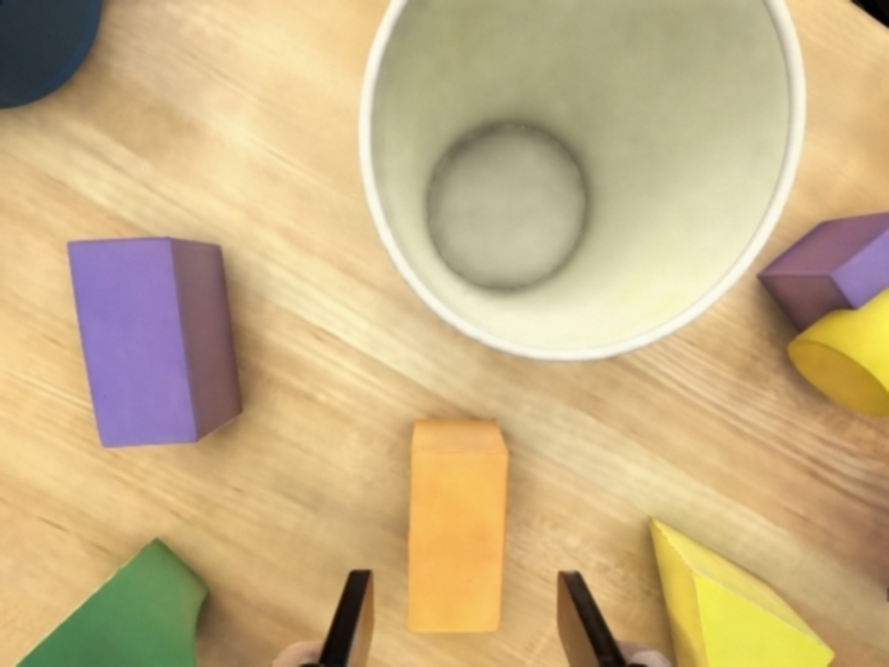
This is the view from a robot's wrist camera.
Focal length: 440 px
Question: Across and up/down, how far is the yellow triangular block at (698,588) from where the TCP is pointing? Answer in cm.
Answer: Right 9.5 centimeters, down 2.2 centimeters.

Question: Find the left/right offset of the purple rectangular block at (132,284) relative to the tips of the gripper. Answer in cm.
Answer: Left 11.7 centimeters.

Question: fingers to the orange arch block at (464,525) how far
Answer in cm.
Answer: 2.7 centimeters.

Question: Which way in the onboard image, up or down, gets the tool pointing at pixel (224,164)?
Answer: Up.

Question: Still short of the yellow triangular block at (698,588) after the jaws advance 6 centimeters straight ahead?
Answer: Nope.

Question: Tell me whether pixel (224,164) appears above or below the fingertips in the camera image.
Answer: Above.

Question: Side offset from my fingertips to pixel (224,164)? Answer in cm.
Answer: Left 10.1 centimeters.

